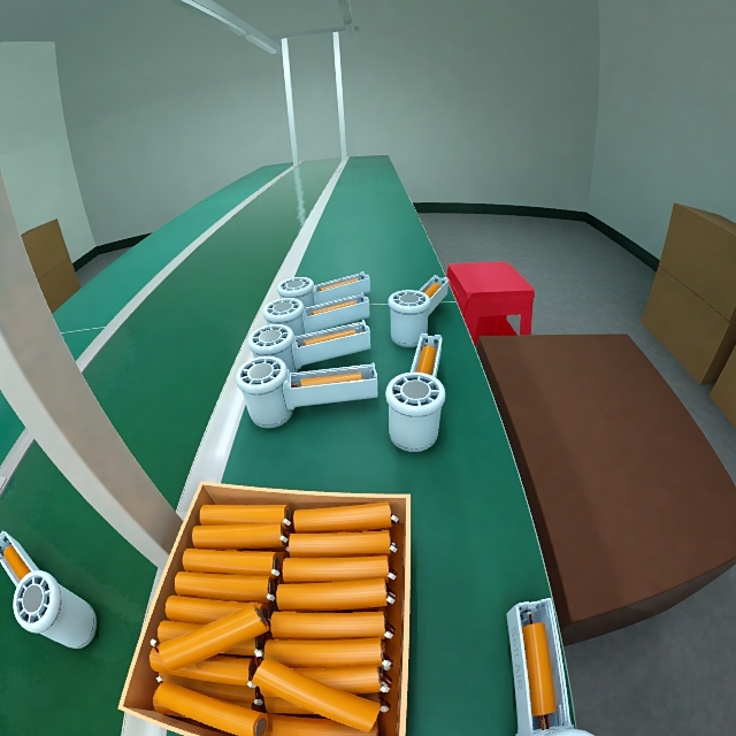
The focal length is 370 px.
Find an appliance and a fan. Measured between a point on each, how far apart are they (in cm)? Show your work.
Appliance: pixel (263, 378), depth ~ 36.8 cm
Fan: pixel (54, 613), depth ~ 16.4 cm
Gap in the image plane ~ 21.8 cm
Depth gap = 36.8 - 16.4 = 20.4 cm
Total distance = sqrt(gap in the image plane**2 + depth gap**2) = sqrt(21.8**2 + 20.4**2) = 29.9 cm
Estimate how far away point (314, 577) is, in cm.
20.2
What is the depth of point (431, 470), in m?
0.346
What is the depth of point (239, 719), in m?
0.121
